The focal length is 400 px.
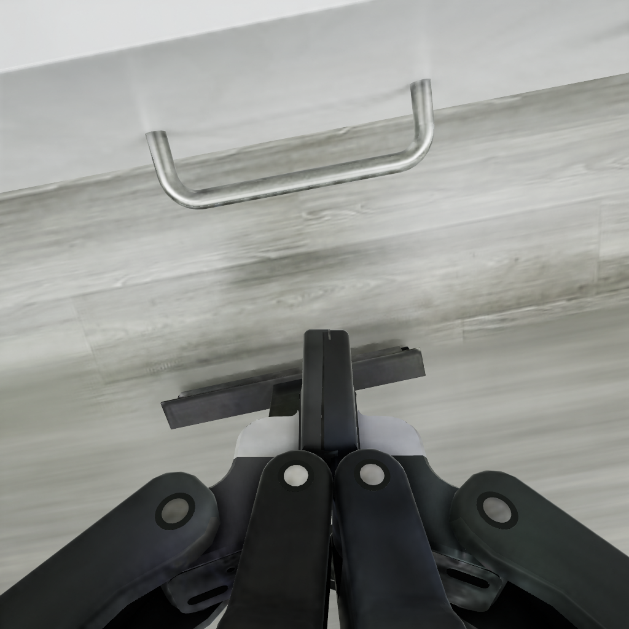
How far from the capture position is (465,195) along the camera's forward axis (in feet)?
2.893

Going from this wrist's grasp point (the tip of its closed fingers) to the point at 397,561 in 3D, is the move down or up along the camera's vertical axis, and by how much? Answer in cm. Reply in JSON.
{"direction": "down", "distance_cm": 2.1}

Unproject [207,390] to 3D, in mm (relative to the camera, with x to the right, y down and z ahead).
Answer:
(-249, 178, 923)

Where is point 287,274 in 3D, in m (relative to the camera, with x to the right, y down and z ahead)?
(-0.062, -0.093, 0.919)

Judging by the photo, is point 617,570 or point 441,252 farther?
point 441,252

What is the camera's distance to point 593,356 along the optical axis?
1.008 metres

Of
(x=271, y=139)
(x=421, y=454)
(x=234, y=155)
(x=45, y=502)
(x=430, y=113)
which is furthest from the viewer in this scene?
(x=45, y=502)

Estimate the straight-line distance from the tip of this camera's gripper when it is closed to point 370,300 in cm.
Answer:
84.7

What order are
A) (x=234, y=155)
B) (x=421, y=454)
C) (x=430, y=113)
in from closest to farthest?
(x=421, y=454) → (x=430, y=113) → (x=234, y=155)

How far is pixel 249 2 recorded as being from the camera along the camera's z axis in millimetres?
74

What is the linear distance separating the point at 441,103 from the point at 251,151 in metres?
0.706

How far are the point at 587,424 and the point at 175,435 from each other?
1097mm

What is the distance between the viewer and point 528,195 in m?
0.887

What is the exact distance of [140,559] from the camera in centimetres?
5.4

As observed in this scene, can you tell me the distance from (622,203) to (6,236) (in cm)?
138.2

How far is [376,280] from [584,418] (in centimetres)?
69.0

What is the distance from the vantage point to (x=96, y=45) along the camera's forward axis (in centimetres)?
7.5

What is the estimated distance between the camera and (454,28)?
98 mm

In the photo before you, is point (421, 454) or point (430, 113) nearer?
point (421, 454)

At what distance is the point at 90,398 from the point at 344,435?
109.6cm

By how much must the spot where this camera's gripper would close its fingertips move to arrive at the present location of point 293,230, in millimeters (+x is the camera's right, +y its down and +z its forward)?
(-51, -202, 782)

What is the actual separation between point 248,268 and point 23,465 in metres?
0.806

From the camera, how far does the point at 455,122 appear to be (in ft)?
2.750

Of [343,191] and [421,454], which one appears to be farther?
[343,191]

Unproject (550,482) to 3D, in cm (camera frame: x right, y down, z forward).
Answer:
(66.6, 47.4, 111.6)

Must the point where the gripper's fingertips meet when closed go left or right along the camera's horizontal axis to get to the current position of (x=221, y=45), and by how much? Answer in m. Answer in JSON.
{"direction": "left", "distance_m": 0.022}

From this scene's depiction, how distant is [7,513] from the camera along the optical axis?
1.083 meters
